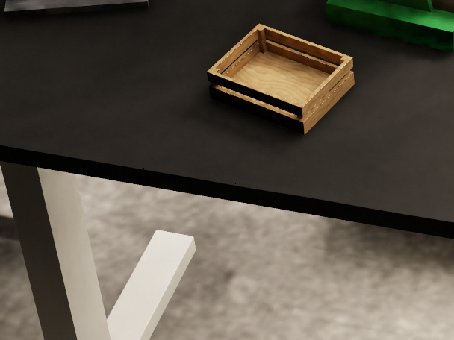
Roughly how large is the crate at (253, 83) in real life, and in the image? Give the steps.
True size ≈ 12.1 cm
Edge pixels: (224, 55), (338, 99)
Apparent size = sqrt((338 - 224)^2 + (99 - 55)^2) = 122 px
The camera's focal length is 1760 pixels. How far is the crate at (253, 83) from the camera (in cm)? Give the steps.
Distance = focal length * true size / apparent size = 1760 * 12.1 / 122 = 174.6 cm
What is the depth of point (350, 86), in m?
1.727
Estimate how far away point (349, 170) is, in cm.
163.9
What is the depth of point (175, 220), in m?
2.719
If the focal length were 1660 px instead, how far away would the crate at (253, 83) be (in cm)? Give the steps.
Distance = focal length * true size / apparent size = 1660 * 12.1 / 122 = 164.6 cm
